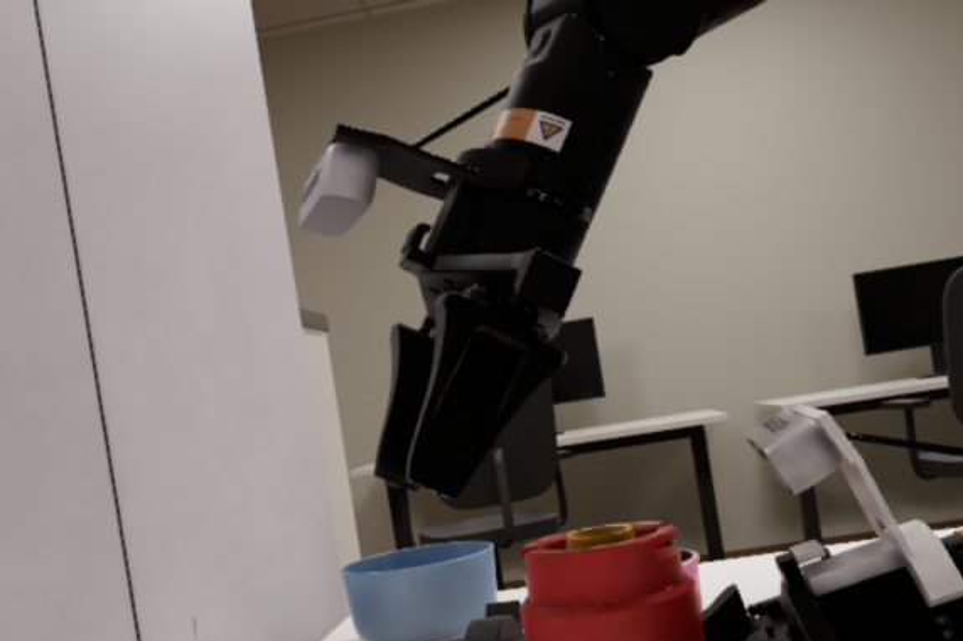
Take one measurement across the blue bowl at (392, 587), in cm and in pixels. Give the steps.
True size ≈ 10.4 cm
Edges: (349, 609), (495, 585)
Apparent size = sqrt((495 - 349)^2 + (609 - 585)^2) = 148 px
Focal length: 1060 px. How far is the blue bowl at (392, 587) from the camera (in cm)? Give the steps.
Distance from the camera = focal length * true size / apparent size = 1060 * 10.4 / 148 = 74.5 cm
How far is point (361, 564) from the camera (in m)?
0.80
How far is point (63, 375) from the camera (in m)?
0.51
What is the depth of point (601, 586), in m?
0.39
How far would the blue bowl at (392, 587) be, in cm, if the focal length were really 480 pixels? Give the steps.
Distance from the camera = focal length * true size / apparent size = 480 * 10.4 / 148 = 33.7 cm
